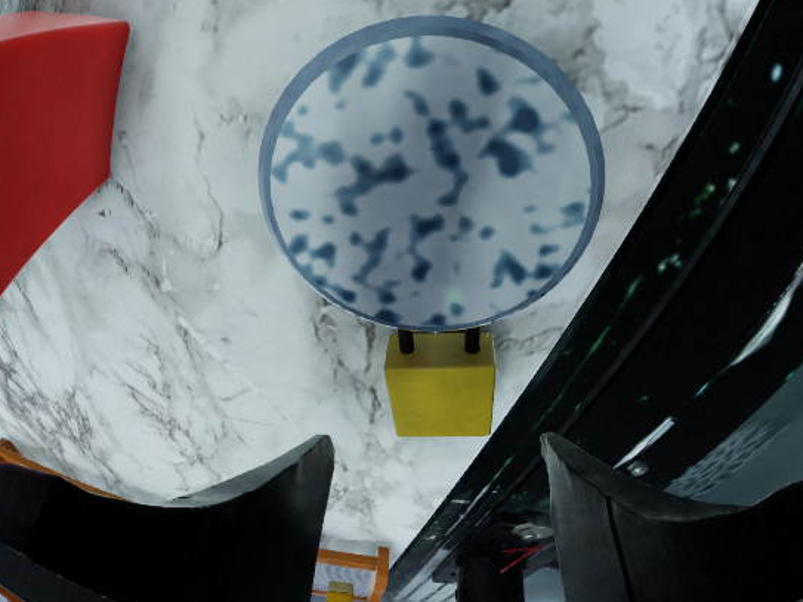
> Along the gripper's pointing direction, would the point at x=190, y=173 lie beyond a 0.037 metres advance? Write 1 for yes and 0 for no.
1
> How far the fingers are from the padlock at x=457, y=388? [m]
Estimated at 0.028 metres.
> is the point at x=800, y=90 left of the jaws
Write 1 for yes and 0 for no.
0
> Find the depth of the point at x=614, y=148. [m]
Maybe 0.116 metres.
> How much further along its pointing direction must the tool tip go to reach the level of the point at x=800, y=90? [m]
0.061 metres in the pointing direction.
